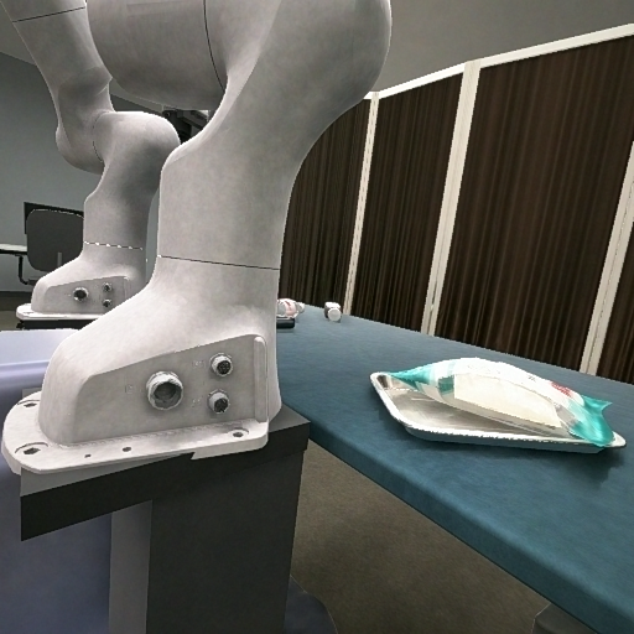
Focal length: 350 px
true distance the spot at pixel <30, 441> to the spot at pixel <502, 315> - 1.42 metres
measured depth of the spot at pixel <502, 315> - 1.33 metres
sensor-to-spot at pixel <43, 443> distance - 0.23 metres
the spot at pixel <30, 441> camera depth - 0.23 metres
